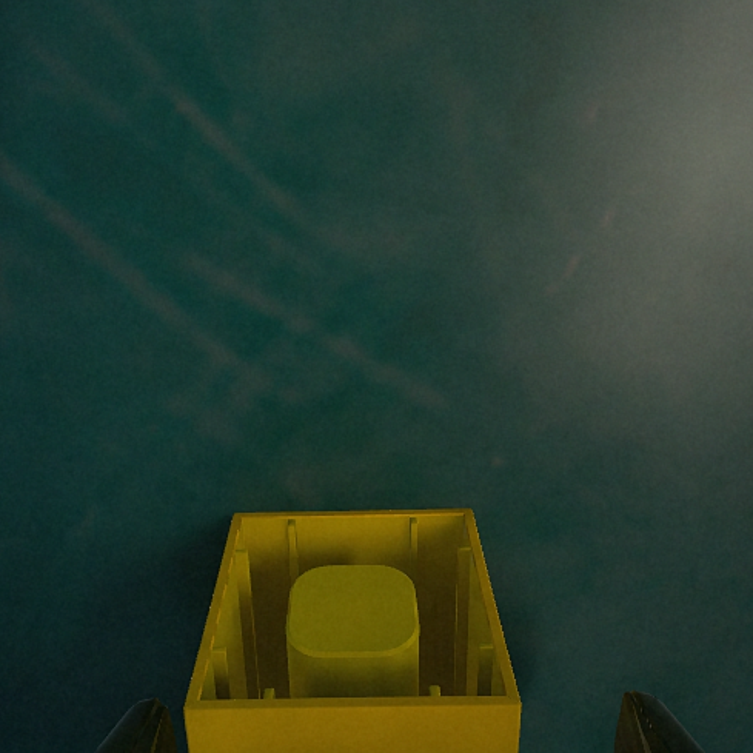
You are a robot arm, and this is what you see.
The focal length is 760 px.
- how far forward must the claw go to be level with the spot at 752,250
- 2.3 cm
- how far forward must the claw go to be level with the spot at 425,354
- 2.1 cm
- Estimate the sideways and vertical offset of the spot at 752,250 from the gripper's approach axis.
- 4.2 cm right, then 5.6 cm up
